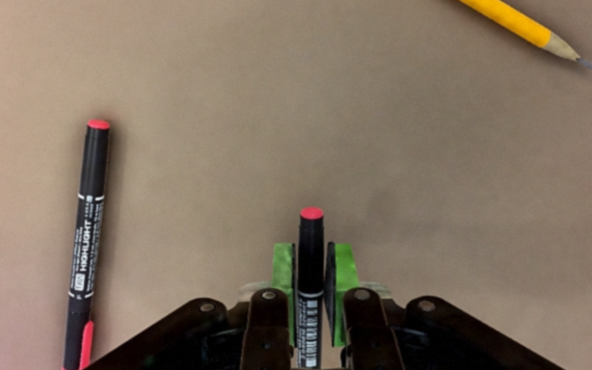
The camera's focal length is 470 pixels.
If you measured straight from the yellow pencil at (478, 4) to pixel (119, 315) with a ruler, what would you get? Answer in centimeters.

approximately 21.9 cm

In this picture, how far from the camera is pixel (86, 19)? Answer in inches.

approximately 7.6 in

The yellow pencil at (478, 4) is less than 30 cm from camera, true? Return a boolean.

true

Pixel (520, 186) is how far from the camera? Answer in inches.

approximately 8.5 in

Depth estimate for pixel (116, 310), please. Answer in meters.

approximately 0.235 m

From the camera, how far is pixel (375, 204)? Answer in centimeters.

approximately 21.8 cm

